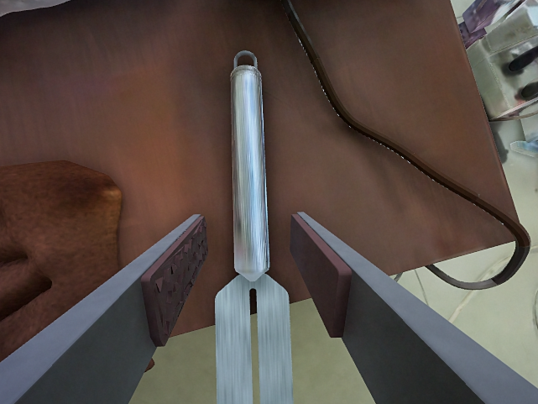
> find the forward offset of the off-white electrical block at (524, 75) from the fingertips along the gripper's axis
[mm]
186 mm forward.
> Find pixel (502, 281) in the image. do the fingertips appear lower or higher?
The fingertips are higher in the image.
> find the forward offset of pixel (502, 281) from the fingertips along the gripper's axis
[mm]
5 mm forward.
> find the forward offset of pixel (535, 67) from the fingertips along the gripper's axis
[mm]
189 mm forward.
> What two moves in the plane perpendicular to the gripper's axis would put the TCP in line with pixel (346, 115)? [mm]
The gripper should go 55 mm right and 59 mm up.
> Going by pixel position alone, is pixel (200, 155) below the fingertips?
No.
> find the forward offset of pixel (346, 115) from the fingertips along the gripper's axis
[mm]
32 mm forward.
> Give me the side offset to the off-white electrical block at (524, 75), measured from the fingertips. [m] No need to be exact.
0.35 m right, roughly.
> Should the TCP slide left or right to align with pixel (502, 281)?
Easy: right.
